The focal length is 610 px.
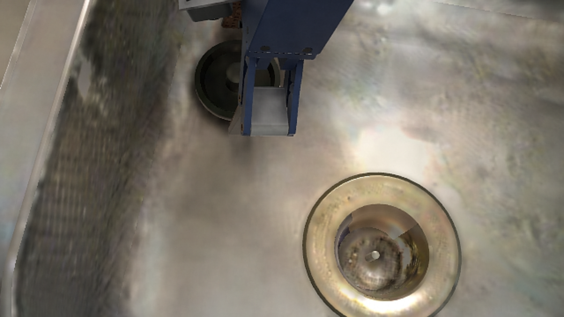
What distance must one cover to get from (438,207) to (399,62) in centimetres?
11.4

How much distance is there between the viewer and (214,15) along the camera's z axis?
1.094 feet

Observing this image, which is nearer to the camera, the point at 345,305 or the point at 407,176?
the point at 345,305

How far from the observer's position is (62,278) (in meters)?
0.31

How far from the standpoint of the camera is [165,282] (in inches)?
15.74

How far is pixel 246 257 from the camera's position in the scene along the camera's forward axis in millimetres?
411

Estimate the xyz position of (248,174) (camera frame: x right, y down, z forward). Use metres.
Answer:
(-0.023, 0.011, 0.429)

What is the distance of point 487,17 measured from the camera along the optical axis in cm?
46.7

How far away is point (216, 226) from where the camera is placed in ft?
1.36

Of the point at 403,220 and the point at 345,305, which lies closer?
the point at 345,305

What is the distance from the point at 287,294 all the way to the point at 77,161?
0.17m

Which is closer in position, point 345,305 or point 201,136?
point 345,305

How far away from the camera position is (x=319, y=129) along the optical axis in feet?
1.46

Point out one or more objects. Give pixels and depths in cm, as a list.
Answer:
- drain strainer [379,235]: 46.7 cm

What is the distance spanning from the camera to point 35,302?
27.8 cm

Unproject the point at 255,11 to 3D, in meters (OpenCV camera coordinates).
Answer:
(-0.013, -0.073, 0.299)

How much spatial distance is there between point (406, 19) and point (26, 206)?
12.52 inches

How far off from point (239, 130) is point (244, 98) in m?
0.07
